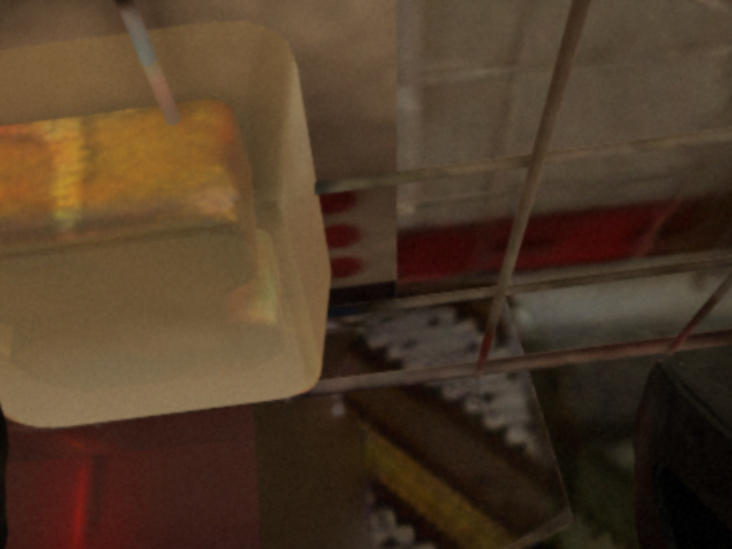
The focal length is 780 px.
Prompt: Can you see whether the wire wall grid near [670, 344] or point [580, 374] is farther from the camera?
A) the wire wall grid near [670, 344]
B) point [580, 374]
Response: B)

Prompt: In this picture, how far from the camera is point [666, 331]?
A) 221 millimeters
B) 315 millimeters
Response: B)

Prompt: Now determine: point [628, 422] or point [678, 435], which is farther from the camera?
A) point [628, 422]
B) point [678, 435]
Response: A)

Prompt: Which is the closer of the two, point [699, 483] or point [508, 464]?
A) point [508, 464]
B) point [699, 483]
Response: B)

Prompt: Quick sanity check: point [586, 341] more than 400 millimeters out from the camera?
A) Yes
B) No
Response: B)

Prompt: How far off is the wire wall grid near [670, 344] from point [508, 464]?
A) 82 millimeters
B) 157 millimeters
C) 42 millimeters
D) 303 millimeters
Response: A)

